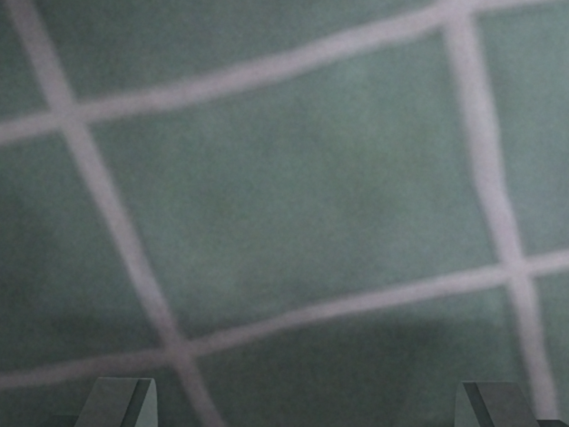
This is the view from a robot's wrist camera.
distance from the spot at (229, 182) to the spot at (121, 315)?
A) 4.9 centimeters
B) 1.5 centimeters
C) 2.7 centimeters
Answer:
C
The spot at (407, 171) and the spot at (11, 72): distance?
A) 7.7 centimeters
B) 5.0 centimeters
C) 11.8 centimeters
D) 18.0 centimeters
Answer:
B
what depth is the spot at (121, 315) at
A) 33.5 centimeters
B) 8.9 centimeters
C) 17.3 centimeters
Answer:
C
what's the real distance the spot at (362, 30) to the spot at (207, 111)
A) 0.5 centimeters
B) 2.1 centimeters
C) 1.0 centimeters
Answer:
B
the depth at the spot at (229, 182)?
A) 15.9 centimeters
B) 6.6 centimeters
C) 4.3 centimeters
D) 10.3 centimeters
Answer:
A
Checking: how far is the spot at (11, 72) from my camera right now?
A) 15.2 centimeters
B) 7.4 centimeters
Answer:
A
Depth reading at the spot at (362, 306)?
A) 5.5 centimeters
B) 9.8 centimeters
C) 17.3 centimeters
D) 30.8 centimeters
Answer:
C
